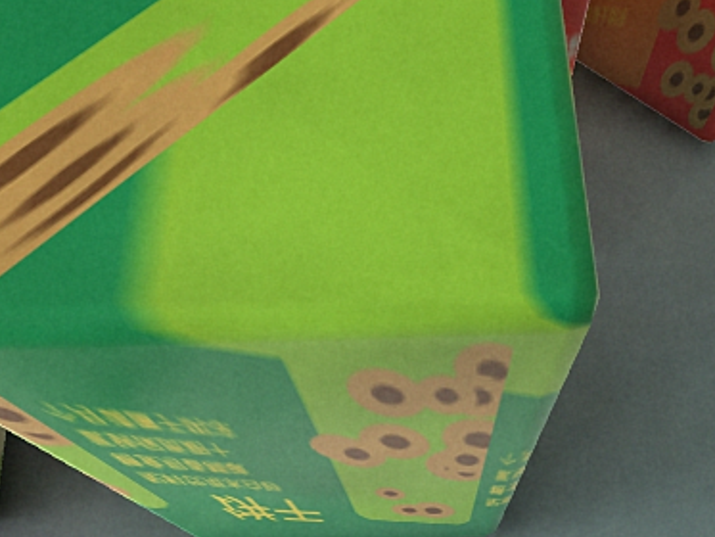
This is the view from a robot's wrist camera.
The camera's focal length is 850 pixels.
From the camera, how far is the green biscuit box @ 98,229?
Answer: 0.065 m
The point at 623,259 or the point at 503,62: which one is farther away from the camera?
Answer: The point at 623,259
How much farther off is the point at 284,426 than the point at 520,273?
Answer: 0.023 m
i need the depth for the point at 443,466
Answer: 0.102 m
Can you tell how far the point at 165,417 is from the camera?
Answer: 0.081 m
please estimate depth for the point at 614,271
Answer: 0.180 m
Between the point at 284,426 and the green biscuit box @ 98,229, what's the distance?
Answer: 0.029 m
